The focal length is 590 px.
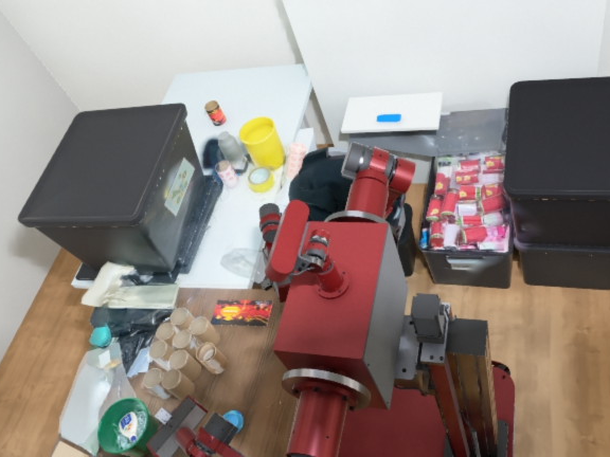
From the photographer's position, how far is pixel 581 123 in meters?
2.037

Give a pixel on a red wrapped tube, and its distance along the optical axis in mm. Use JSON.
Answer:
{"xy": [474, 234], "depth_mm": 2301}

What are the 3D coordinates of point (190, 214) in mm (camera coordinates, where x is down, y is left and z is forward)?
(-53, 424, 2186)

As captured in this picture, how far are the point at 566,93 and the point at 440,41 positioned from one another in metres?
0.508

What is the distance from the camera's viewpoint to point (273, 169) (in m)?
2.340

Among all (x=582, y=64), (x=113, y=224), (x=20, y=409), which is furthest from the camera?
(x=20, y=409)

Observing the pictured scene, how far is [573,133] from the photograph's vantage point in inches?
79.55

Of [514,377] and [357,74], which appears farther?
[357,74]

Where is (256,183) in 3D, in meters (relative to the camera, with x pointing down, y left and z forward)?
(-0.173, 0.185, 2.268)

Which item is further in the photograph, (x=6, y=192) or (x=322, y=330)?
(x=6, y=192)

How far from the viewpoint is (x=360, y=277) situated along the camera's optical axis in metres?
1.158

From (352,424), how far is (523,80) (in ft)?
4.690

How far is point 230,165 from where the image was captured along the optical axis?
2294 mm

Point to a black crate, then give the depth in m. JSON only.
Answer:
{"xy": [144, 175], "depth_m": 1.892}

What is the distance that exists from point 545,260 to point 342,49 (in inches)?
46.18

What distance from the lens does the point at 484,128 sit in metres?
2.485

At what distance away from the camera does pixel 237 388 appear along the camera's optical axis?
1762 millimetres

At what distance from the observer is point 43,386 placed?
2908mm

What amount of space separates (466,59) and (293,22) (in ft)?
2.289

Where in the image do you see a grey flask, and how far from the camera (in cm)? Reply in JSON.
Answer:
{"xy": [225, 144], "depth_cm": 226.1}

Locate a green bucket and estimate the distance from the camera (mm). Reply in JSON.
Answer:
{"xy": [122, 406], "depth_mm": 1749}
